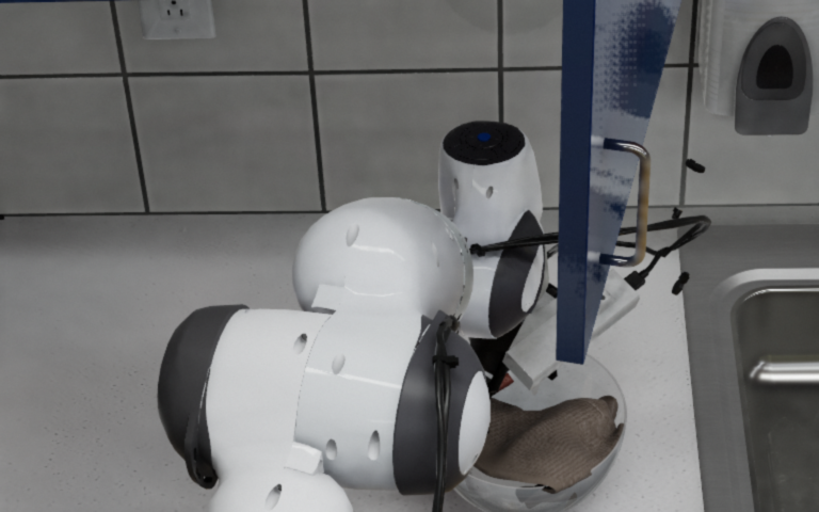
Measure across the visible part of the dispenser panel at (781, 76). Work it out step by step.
Real size ≈ 7.7 cm
Edges: (736, 74), (813, 78)
Size in the image = √((813 - 736)² + (78 - 74)²) = 77 px
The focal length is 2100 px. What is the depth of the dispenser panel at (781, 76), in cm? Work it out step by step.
Distance from the camera = focal length × real size / size in the image = 2100 × 7.7 / 77 = 210.0 cm
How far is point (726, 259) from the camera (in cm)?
229.6
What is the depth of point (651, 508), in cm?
205.3
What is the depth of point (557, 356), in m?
1.413
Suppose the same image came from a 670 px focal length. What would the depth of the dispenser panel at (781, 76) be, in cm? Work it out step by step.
Distance from the camera = focal length × real size / size in the image = 670 × 7.7 / 77 = 67.0 cm
